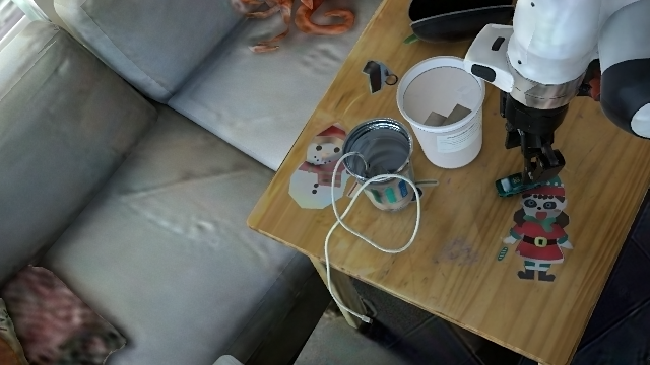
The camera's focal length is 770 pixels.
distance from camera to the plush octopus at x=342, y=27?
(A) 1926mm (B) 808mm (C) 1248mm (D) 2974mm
(A) 1926mm
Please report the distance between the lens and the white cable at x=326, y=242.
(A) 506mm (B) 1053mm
(B) 1053mm
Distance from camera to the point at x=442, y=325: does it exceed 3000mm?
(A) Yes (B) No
(B) No
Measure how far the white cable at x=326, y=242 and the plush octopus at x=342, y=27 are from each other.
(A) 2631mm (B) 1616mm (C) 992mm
(C) 992mm
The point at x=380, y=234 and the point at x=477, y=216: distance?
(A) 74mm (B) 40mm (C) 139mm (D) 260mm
(C) 139mm
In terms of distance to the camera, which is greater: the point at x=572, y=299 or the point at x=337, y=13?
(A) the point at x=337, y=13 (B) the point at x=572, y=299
(A) the point at x=337, y=13
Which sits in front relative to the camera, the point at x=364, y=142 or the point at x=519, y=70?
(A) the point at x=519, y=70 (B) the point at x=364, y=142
(A) the point at x=519, y=70
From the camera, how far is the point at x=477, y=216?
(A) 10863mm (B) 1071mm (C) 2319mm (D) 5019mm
(B) 1071mm
